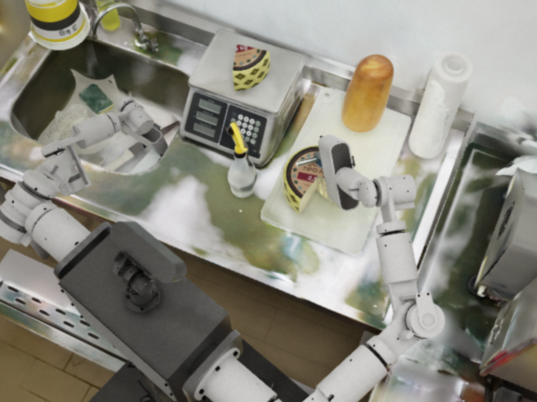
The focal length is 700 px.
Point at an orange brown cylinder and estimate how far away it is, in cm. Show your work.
Pixel: (365, 101)
Endpoints: (348, 87), (387, 99)
Apparent span = sqrt((387 - 348)^2 + (99 - 87)^2) = 41 px
Real span: about 12.0 cm
Depth = focal length * real span / apparent span = 700 * 12.0 / 41 = 204.9 cm
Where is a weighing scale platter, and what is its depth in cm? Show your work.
Pixel: (215, 83)
Endpoints: (202, 55), (292, 88)
Apparent span = sqrt((292 - 202)^2 + (88 - 55)^2) = 96 px
Real span: about 29.1 cm
Depth = focal length * real span / apparent span = 700 * 29.1 / 96 = 212.2 cm
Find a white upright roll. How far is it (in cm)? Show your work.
Pixel: (427, 138)
Endpoints: (422, 98), (457, 110)
Apparent span = sqrt((457 - 422)^2 + (110 - 98)^2) = 37 px
Real span: about 10.2 cm
Depth = focal length * real span / apparent span = 700 * 10.2 / 37 = 193.0 cm
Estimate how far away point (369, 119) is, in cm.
207.5
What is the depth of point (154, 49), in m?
2.290
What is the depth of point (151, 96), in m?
2.458
